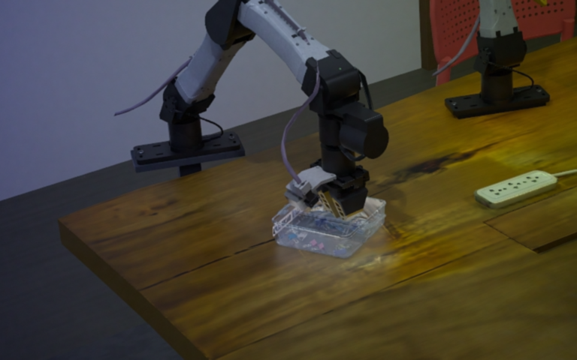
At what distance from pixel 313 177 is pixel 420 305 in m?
0.309

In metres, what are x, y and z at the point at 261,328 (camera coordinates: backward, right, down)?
(-2.299, -0.042, 0.226)

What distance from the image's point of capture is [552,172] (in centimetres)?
270.1

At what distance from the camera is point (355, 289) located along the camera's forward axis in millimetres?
2381

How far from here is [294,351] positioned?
7.326 feet

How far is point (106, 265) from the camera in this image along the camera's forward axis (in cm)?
252.7

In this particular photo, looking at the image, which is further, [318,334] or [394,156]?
[394,156]

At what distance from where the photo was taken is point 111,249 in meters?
2.563

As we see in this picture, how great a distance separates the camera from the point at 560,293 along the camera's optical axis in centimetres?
232.5

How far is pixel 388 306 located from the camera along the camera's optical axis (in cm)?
232.9

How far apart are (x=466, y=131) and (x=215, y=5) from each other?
602 millimetres

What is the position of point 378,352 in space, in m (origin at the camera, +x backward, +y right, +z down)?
(-2.214, 0.132, 0.253)

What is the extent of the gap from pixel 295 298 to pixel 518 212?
1.485ft

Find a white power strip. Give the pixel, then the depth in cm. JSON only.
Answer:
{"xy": [530, 181], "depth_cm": 263.4}

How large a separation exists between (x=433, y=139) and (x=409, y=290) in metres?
0.567

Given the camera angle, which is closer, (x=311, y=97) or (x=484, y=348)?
(x=484, y=348)

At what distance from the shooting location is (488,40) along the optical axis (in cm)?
288.0

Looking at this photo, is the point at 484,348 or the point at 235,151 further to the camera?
the point at 235,151
